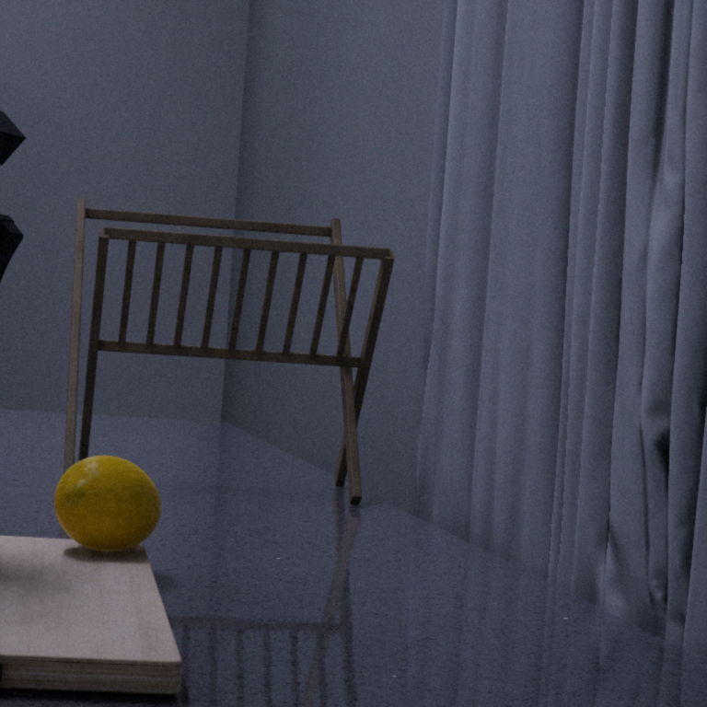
object width the yellow lemon: 0.08 m
the yellow lemon range from camera: 1.02 m
spatial distance the wooden rack at (341, 358) to the yellow lemon at (118, 497): 0.69 m
the wooden rack depth (from camera): 1.68 m
